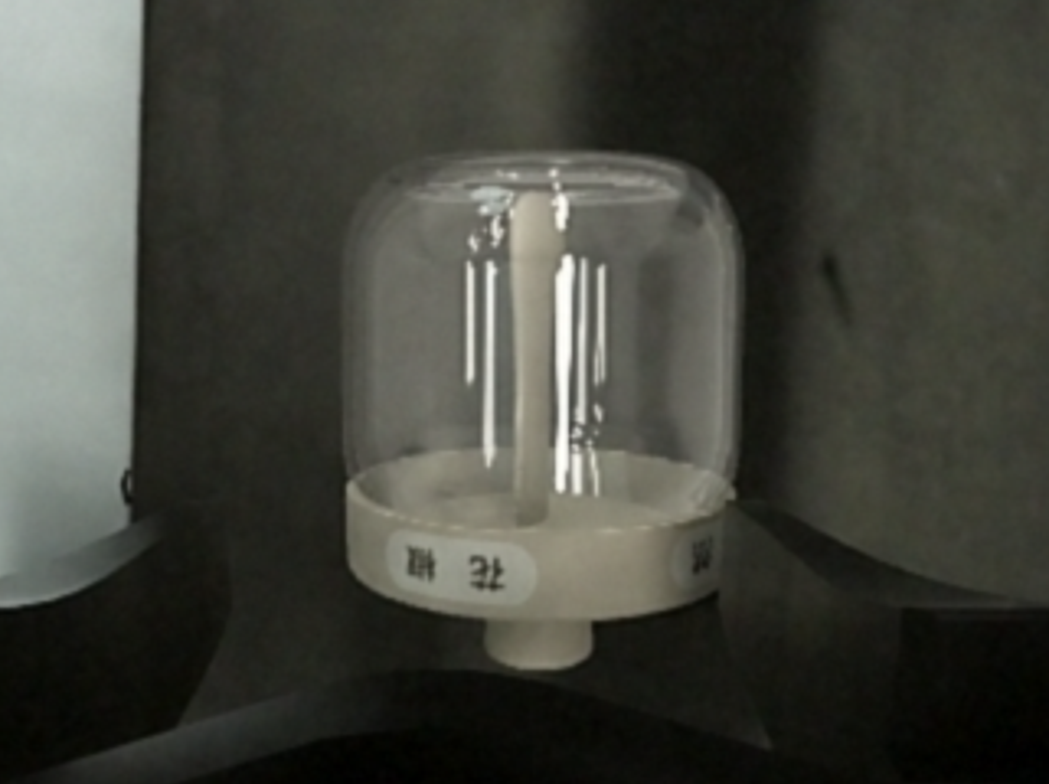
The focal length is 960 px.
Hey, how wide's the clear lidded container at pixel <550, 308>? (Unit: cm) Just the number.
7.3

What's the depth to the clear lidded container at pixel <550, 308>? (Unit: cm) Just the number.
15.6

